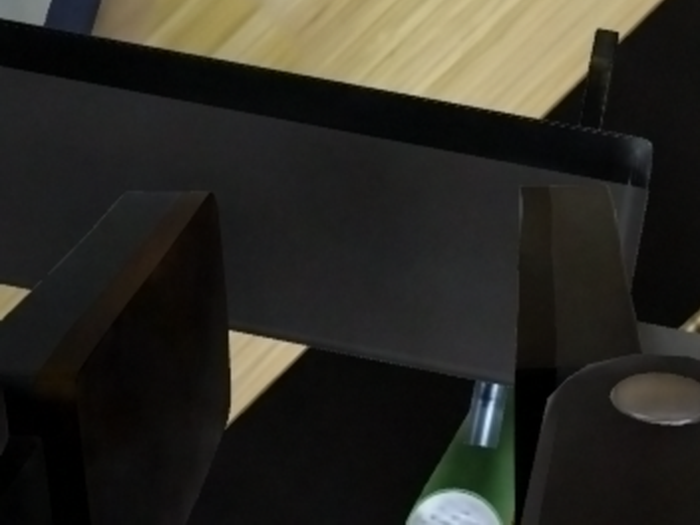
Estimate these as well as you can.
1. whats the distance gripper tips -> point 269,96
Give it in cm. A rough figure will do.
5cm
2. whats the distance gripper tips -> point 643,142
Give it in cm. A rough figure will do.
5cm
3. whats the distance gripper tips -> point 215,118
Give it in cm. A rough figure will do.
5cm
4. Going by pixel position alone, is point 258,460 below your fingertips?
yes
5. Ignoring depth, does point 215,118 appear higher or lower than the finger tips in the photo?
higher
